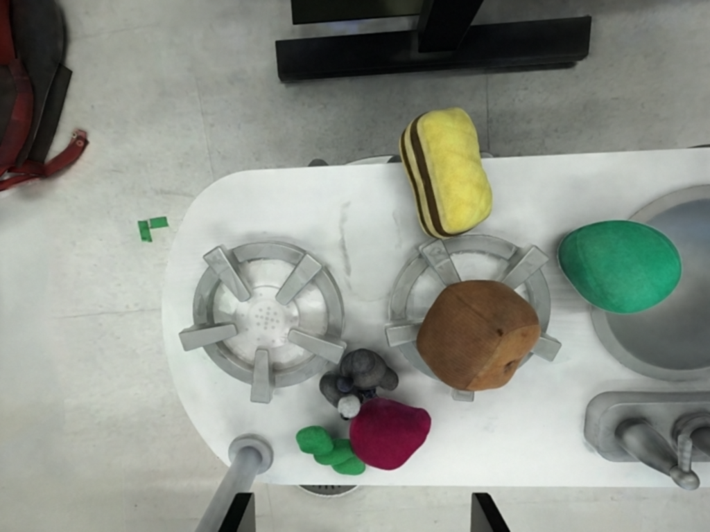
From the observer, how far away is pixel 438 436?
29.2 cm

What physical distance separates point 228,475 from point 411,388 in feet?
0.57

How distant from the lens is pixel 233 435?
302 mm

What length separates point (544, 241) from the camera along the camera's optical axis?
0.840 feet

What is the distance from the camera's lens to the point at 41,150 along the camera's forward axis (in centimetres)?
69.4

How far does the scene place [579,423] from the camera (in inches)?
11.14

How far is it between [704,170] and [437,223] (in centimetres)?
22.0

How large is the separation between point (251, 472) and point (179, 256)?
200mm

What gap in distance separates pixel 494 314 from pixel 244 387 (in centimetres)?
23.0

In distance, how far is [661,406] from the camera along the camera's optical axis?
0.26 metres

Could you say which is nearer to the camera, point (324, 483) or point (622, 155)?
point (622, 155)

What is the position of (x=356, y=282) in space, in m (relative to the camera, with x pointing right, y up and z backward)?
(0.002, -0.015, -0.270)

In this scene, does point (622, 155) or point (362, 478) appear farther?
point (362, 478)

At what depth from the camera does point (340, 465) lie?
0.941 feet

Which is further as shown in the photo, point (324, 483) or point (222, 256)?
point (324, 483)

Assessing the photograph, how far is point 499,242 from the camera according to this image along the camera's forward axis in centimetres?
24.6

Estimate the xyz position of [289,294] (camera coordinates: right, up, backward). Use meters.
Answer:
(-0.052, -0.023, -0.248)
